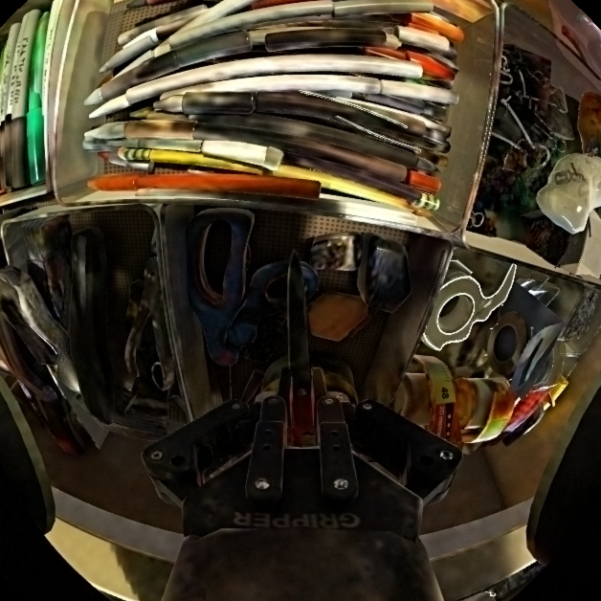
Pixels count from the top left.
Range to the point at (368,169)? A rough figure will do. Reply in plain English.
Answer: Depth: 12 cm.
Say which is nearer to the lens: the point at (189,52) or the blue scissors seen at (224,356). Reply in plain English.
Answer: The point at (189,52), I think.
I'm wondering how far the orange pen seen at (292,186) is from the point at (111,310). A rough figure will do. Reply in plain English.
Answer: It's about 19 cm.
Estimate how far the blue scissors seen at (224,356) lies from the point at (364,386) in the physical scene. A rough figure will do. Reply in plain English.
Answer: About 13 cm apart.
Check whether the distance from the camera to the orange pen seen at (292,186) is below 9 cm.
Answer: No
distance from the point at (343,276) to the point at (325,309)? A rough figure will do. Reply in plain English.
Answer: Straight line: 3 cm.
